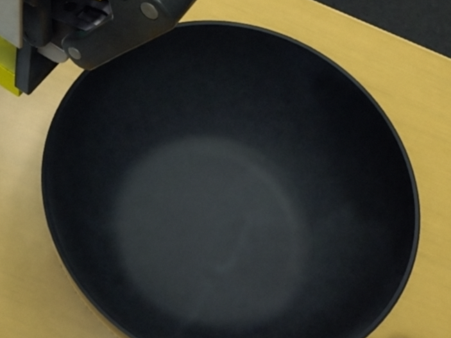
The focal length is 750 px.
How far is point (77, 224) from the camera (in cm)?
35.2
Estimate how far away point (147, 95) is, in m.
0.387
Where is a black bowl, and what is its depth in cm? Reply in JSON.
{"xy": [221, 129], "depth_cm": 41.0}
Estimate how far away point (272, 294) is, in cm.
37.3
